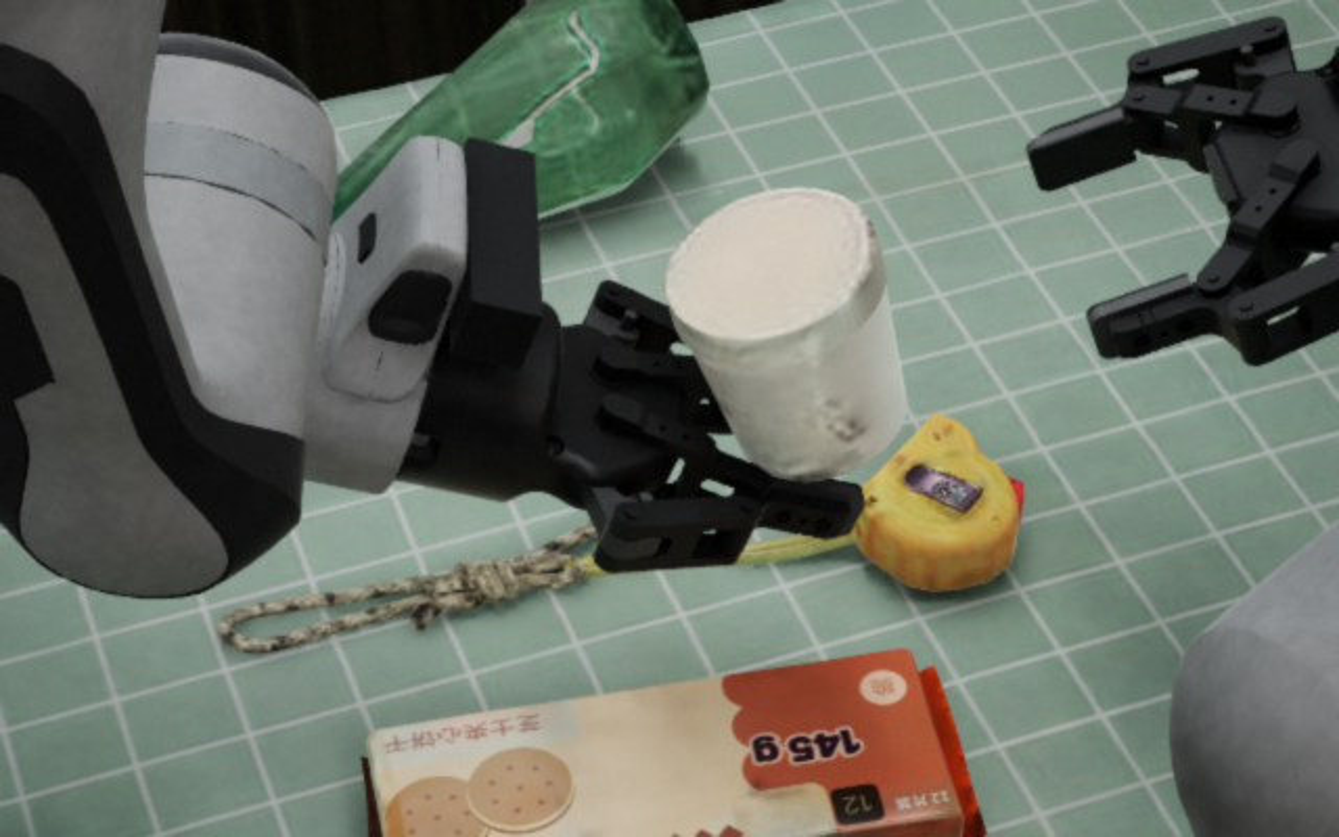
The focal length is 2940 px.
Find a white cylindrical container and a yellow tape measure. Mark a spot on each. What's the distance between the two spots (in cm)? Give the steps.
White cylindrical container: pixel (819, 427), depth ≈ 104.4 cm
Yellow tape measure: pixel (936, 513), depth ≈ 125.4 cm
Difference in the image plane ≈ 7.1 cm
Depth difference = 125.4 − 104.4 = 21.0 cm
Straight-line distance = √(difference in the image plane² + depth difference²) = √(7.1² + 21.0²) = 22.2 cm
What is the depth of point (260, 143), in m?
0.926
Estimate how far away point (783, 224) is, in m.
1.045
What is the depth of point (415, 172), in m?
1.008
